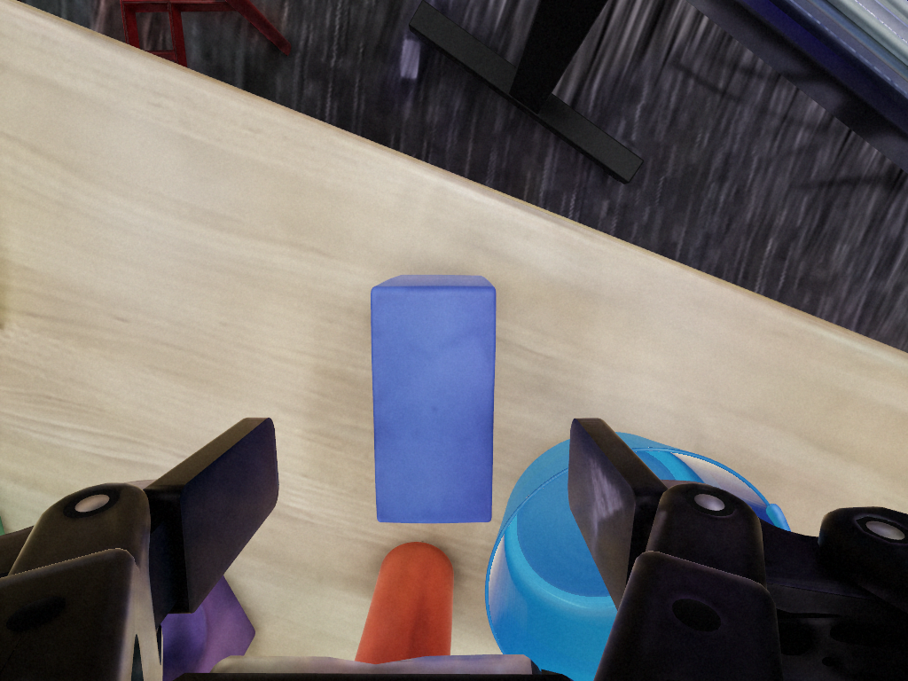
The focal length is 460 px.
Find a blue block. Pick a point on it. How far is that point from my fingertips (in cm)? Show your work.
Where the fingertips would meet: pixel (425, 443), depth ~ 11.7 cm
Blue block: pixel (435, 359), depth ~ 13.5 cm
Ahead = object depth - fingertip depth = 13.5 - 11.7 = 1.8 cm
Right of the fingertips ~ 0.2 cm
Down from the fingertips ~ -2.1 cm
Total distance = sqrt(ahead**2 + right**2 + down**2) = sqrt(1.8**2 + 0.2**2 + (-2.1)**2) = 2.8 cm
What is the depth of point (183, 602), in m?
0.07
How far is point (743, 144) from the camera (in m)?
1.12
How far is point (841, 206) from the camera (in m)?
1.14
